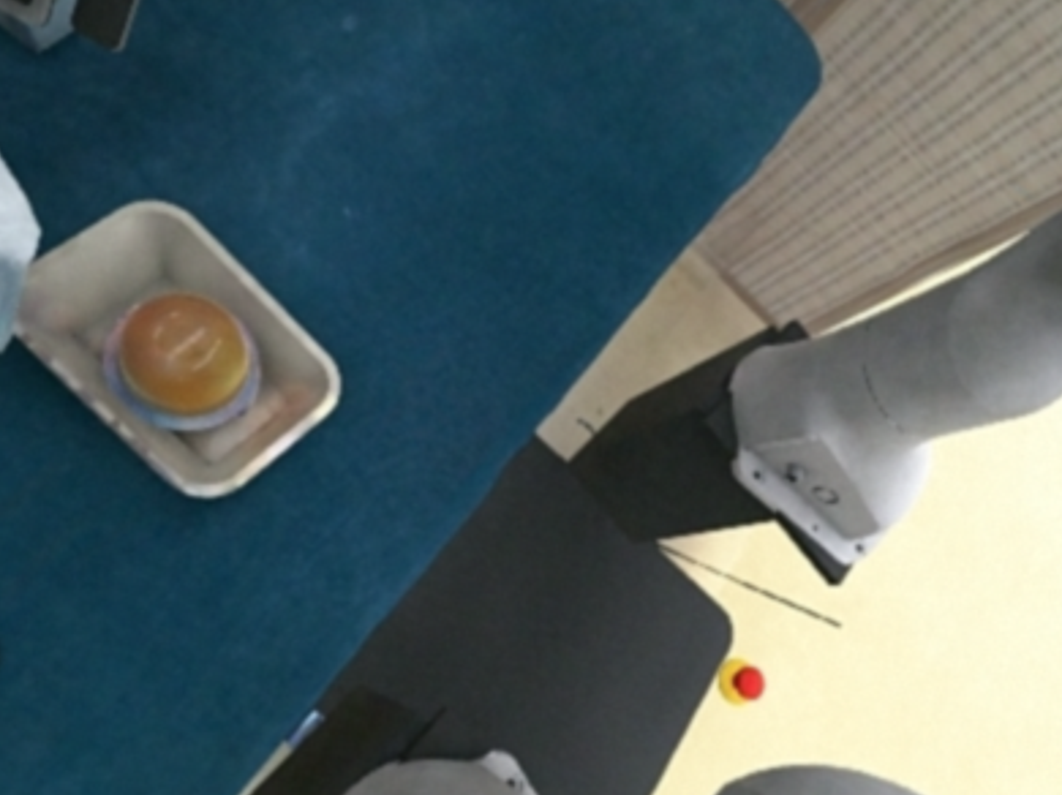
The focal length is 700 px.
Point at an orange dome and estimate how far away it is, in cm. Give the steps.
Location: (183, 341)
Endpoints: (130, 310), (236, 416)
Size in pixels = √((236 - 130)² + (416 - 310)²) = 150 px
True size ≈ 8.8 cm
Distance = focal length × true size / size in pixels = 700 × 8.8 / 150 = 41.1 cm
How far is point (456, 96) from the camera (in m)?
0.62
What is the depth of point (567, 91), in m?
0.67
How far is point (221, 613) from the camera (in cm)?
45.4
